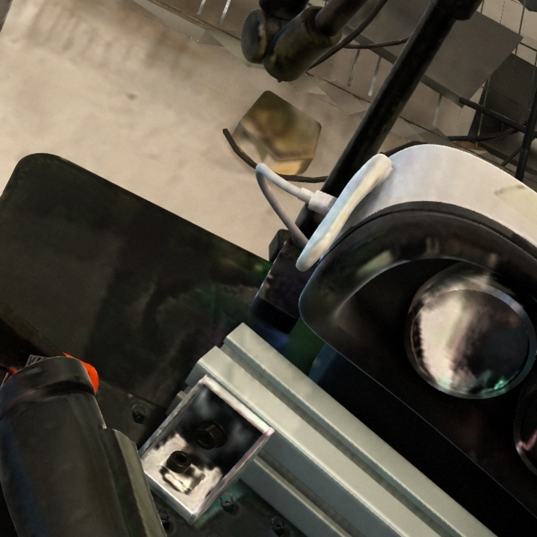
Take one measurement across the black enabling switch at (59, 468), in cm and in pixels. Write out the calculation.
Real size ≈ 5.9 cm
Edge pixels: (2, 488), (134, 443)
Size in pixels = √((134 - 2)² + (488 - 443)²) = 139 px
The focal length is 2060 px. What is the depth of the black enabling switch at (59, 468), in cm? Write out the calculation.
Depth = focal length · real size / size in pixels = 2060 · 5.9 / 139 = 87.4 cm
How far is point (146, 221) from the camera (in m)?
1.031
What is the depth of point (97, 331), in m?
0.966
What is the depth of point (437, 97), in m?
2.450
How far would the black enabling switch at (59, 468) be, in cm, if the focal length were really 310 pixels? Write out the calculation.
Depth = focal length · real size / size in pixels = 310 · 5.9 / 139 = 13.2 cm
